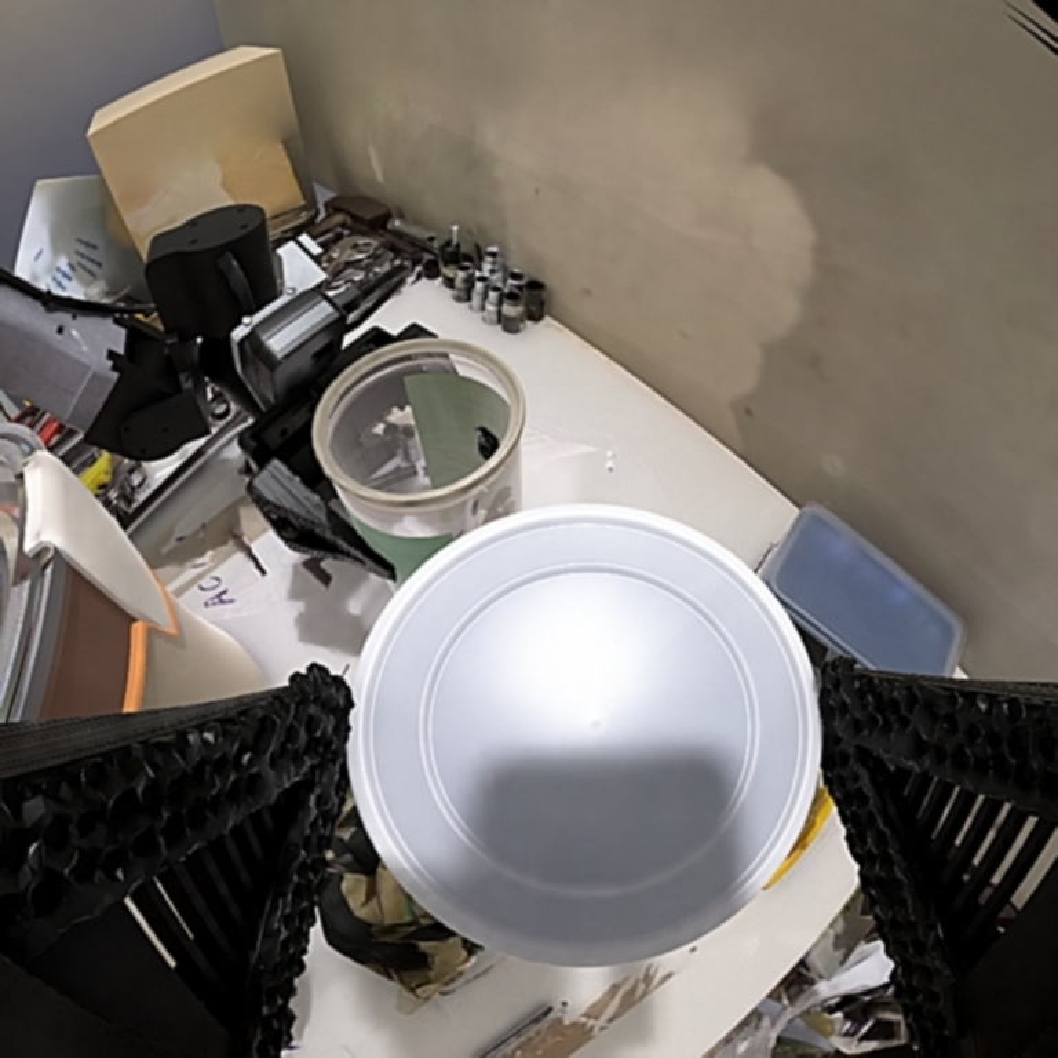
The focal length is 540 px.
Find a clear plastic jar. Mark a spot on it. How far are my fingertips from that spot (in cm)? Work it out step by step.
Where the fingertips would meet: pixel (593, 713), depth ≈ 9.0 cm
Clear plastic jar: pixel (415, 423), depth ≈ 26.8 cm
Ahead = object depth − fingertip depth = 26.8 − 9.0 = 17.8 cm
Right of the fingertips ≈ -7.0 cm
Down from the fingertips ≈ -8.7 cm
Straight-line distance = √(ahead² + right² + down²) = √(17.8² + (-7.0)² + (-8.7)²) = 21.0 cm
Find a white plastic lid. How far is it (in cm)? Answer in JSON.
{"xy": [557, 666], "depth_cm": 9.3}
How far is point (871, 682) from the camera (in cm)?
7.3
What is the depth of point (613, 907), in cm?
7.2
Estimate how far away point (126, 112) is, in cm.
34.1
